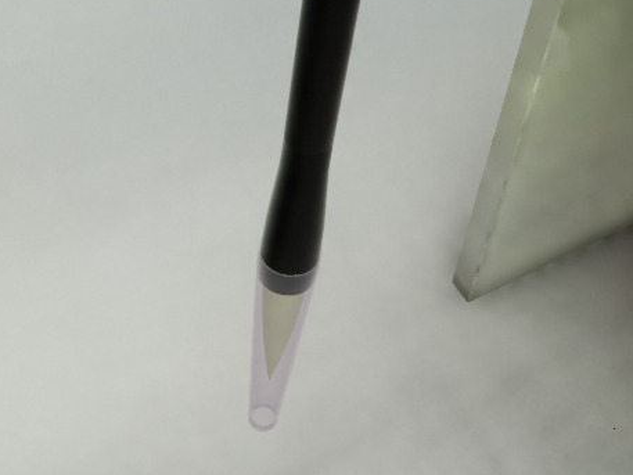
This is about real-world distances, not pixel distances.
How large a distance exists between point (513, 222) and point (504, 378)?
0.056 meters

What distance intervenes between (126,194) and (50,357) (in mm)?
75

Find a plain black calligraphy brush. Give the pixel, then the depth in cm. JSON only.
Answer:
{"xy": [328, 15], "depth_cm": 17.2}

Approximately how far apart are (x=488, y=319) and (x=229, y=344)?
94 mm

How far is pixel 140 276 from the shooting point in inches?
15.68

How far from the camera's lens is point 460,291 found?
400mm

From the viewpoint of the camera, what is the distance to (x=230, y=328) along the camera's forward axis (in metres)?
0.387

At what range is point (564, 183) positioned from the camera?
36.5cm

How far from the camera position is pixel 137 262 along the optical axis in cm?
40.2

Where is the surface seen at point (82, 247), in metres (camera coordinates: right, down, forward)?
(-0.087, 0.004, 0.405)

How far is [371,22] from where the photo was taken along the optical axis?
486 millimetres

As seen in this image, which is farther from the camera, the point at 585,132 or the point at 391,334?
the point at 391,334

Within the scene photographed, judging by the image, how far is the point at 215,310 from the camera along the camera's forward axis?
1.283ft

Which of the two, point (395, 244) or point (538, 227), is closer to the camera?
point (538, 227)

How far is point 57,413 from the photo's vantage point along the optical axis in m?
0.364

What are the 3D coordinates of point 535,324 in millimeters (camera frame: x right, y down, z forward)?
(80, 32, 394)

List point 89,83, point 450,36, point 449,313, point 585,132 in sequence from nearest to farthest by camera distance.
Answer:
point 585,132 → point 449,313 → point 89,83 → point 450,36

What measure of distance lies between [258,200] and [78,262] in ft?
0.237
